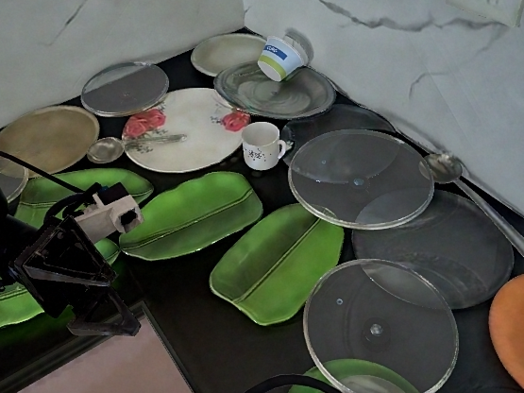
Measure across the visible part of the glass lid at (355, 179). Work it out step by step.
Actual span ~ 23.1 cm
Edge pixels: (287, 179), (433, 179)
Apparent span = 433 - 287 = 146 px
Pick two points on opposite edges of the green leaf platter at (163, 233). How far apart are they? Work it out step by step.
Actual span ~ 24.5 cm
Edge pixels: (121, 249), (252, 187)
Apparent span = sqrt((252 - 121)**2 + (249 - 187)**2) = 145 px
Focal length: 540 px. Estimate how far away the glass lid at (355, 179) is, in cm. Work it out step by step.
Distance = focal length * actual span / apparent span = 540 * 23.1 / 146 = 85.4 cm
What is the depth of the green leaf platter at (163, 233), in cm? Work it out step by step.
Distance = focal length * actual span / apparent span = 540 * 24.5 / 145 = 91.2 cm
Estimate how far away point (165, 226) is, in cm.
90.3
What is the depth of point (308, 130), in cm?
104.3
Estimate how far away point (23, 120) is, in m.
1.165
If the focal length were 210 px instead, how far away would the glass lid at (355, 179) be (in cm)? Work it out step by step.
Distance = focal length * actual span / apparent span = 210 * 23.1 / 146 = 33.2 cm
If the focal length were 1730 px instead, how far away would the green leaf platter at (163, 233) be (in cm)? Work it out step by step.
Distance = focal length * actual span / apparent span = 1730 * 24.5 / 145 = 292.3 cm
